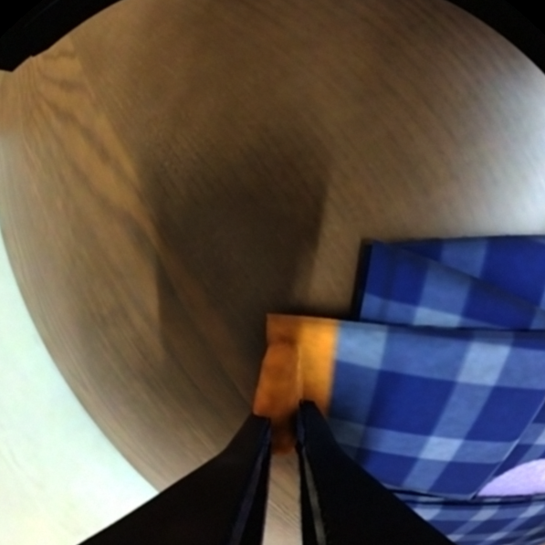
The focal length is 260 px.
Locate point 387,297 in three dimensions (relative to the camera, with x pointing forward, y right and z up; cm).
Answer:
(6.8, 3.2, -0.6)

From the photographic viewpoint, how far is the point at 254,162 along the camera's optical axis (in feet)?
0.270

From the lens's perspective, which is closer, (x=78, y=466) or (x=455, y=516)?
(x=455, y=516)

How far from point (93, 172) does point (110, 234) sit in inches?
1.54

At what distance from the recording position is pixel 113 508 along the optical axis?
0.211m

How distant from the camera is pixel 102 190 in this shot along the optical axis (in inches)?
4.63

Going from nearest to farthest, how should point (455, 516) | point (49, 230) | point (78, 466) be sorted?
point (455, 516), point (49, 230), point (78, 466)

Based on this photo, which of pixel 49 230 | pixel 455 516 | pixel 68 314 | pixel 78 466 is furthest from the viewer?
pixel 78 466

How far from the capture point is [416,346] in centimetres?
6.3

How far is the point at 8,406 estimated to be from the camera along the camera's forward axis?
7.27 inches

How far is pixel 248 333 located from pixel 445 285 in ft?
0.243

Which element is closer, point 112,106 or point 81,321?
point 112,106

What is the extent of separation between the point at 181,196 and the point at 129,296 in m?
0.069

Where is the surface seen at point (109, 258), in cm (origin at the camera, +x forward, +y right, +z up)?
(13.0, -9.3, 1.0)

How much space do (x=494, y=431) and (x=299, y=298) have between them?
0.089 m

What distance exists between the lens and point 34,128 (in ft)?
0.474

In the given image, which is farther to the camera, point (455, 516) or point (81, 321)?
point (81, 321)

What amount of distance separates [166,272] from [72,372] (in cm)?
25.7

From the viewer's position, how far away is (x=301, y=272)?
8.7cm

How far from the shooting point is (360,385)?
0.243ft

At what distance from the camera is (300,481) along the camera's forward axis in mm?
63

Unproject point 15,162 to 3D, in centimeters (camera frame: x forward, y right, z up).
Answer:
(17.9, -29.1, 13.8)

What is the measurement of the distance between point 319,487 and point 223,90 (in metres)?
0.117
